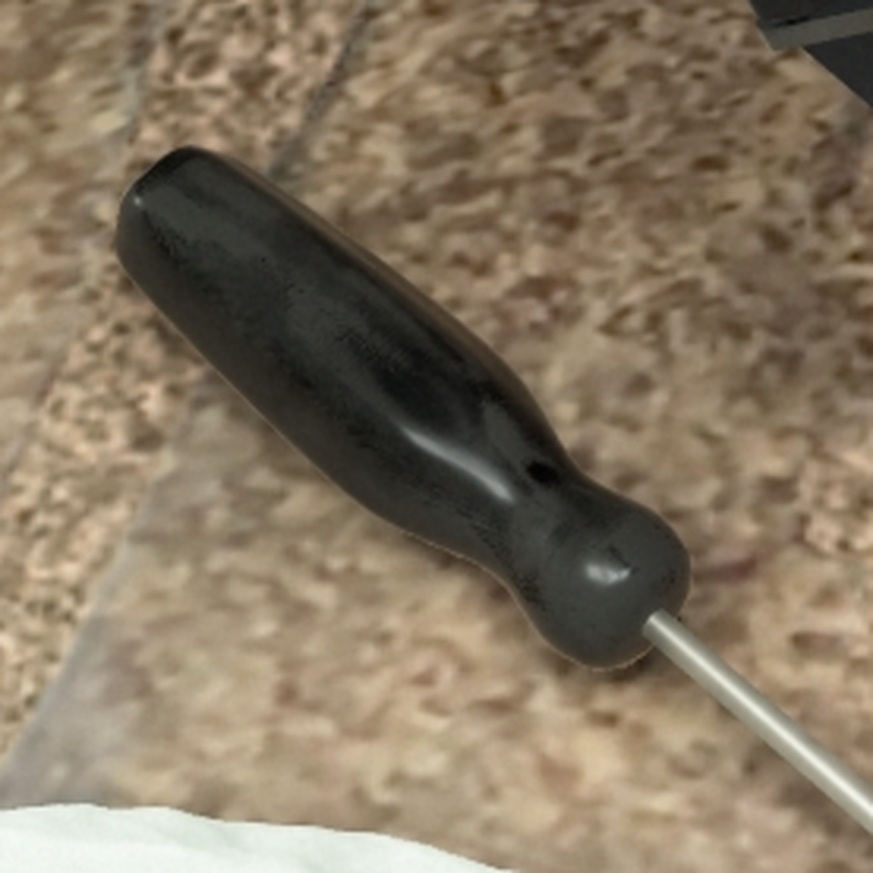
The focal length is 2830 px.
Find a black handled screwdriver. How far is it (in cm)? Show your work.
Location: (297, 326)
Edge pixels: (540, 636), (647, 507)
Span in pixels = sqrt((647 - 540)**2 + (636 - 507)**2) = 168 px
Actual span ~ 2.5 cm
Distance = focal length * actual span / span in pixels = 2830 * 2.5 / 168 = 42.1 cm
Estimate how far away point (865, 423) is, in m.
0.445
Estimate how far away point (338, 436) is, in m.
0.425
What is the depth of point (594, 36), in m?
0.482
